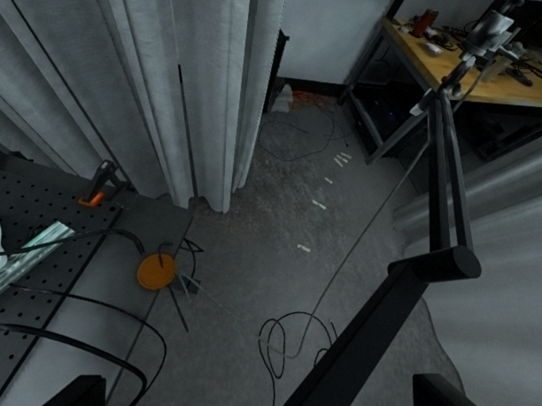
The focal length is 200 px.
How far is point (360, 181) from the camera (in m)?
1.861
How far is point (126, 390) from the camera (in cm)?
91.8
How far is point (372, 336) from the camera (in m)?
0.159
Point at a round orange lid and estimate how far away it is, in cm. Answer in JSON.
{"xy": [158, 279], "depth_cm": 39.7}
